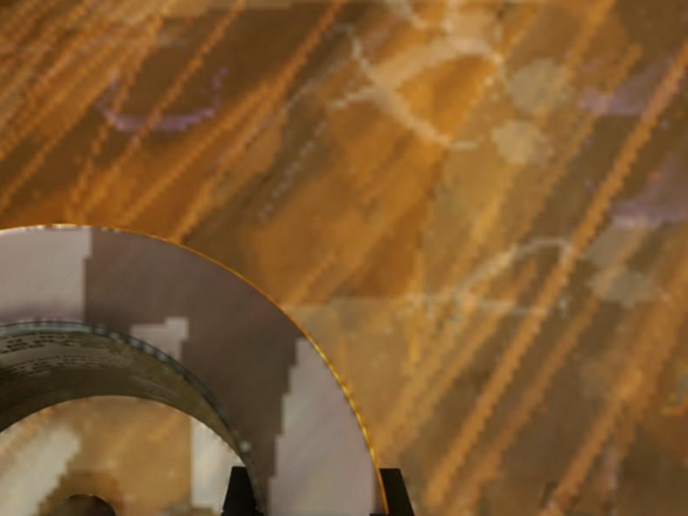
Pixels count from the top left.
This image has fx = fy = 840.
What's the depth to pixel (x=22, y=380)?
16.6 centimeters.
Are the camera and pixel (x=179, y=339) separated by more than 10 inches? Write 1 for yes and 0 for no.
0
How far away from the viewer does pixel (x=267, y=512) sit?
13.2 centimeters.
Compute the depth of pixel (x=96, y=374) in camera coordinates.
17.1 centimeters.
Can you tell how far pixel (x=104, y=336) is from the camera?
14.3 centimeters.
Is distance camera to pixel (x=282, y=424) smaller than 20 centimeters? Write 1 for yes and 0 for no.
1
